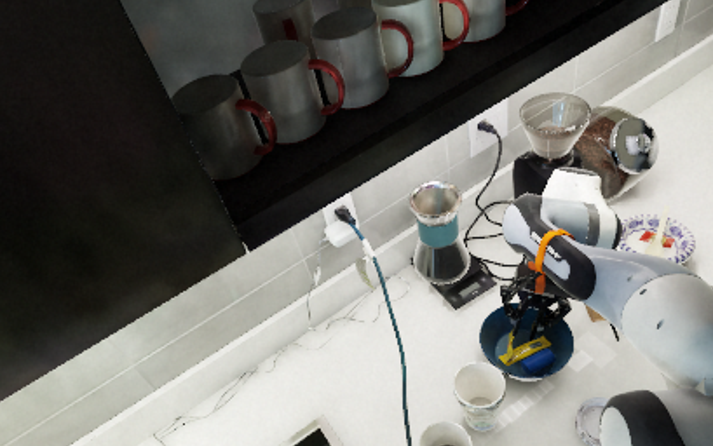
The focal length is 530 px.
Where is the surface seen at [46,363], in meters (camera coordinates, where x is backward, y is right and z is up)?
(-0.526, -0.316, -0.143)

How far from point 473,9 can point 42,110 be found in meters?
0.527

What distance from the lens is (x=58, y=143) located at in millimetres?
426

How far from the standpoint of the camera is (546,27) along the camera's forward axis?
0.728m

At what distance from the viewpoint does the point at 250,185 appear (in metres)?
0.615

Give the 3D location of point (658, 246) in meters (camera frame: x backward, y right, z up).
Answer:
(-1.193, 0.652, -0.052)

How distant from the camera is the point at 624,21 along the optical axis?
2.515 ft

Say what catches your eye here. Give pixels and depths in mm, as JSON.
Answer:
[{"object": "mug", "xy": [488, 9], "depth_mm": 707}, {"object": "glass coffee carafe", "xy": [440, 263], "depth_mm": 1212}]

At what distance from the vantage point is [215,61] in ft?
2.623

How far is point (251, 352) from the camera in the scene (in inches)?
46.64

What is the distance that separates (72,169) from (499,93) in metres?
0.508

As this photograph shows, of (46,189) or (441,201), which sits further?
(441,201)

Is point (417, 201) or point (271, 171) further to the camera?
point (417, 201)

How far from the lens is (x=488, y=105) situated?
0.699 metres

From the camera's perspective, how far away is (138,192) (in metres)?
0.488

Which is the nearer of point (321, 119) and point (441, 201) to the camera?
point (321, 119)

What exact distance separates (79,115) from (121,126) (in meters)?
0.034

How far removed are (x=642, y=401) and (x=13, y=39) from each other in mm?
653
